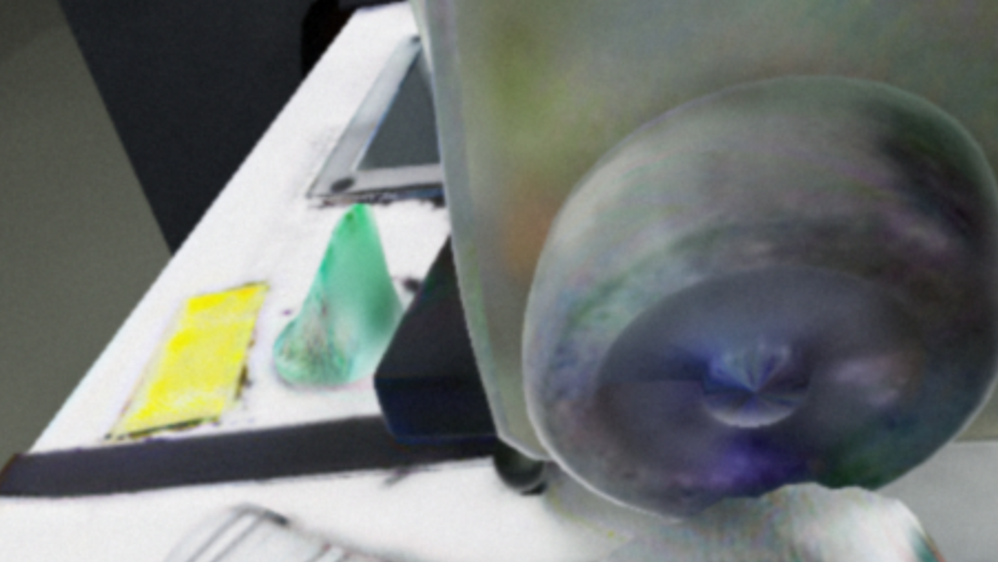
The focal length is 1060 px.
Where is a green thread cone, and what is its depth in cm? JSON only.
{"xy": [348, 288], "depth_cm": 26.0}
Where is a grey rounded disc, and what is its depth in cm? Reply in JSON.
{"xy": [850, 240], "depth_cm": 13.8}
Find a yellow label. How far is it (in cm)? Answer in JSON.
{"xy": [193, 377], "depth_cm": 28.4}
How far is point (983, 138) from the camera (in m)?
0.166
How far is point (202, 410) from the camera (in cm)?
27.1
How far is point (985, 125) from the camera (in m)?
0.165
